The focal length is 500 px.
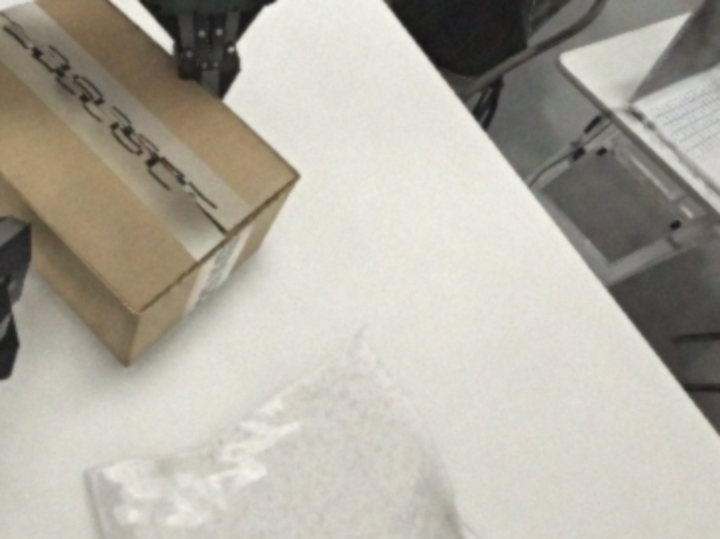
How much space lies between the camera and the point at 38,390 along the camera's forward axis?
295 mm

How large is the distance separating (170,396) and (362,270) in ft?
0.62

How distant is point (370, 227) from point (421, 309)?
8.4cm

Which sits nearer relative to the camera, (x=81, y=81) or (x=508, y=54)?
(x=81, y=81)

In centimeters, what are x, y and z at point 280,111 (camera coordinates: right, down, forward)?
(-8.0, -15.9, 47.9)

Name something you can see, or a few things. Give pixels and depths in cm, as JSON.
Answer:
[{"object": "brown cardboard box", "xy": [67, 144], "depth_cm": 25.8}, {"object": "laptop", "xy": [677, 115], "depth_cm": 99.0}]

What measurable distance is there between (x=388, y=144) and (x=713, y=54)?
888mm

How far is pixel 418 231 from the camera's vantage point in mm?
488

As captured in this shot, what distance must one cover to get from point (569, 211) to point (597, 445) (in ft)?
5.08

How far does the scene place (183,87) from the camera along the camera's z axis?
0.31 m

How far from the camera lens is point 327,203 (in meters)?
0.46

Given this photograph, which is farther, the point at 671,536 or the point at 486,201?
the point at 486,201

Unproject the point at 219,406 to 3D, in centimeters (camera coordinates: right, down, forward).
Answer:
(-9.7, 9.1, 34.3)

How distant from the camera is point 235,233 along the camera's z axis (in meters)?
0.28

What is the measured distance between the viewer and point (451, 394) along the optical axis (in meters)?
0.43

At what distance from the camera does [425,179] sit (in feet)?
1.72

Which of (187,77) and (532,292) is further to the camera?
(532,292)

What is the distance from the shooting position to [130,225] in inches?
10.12
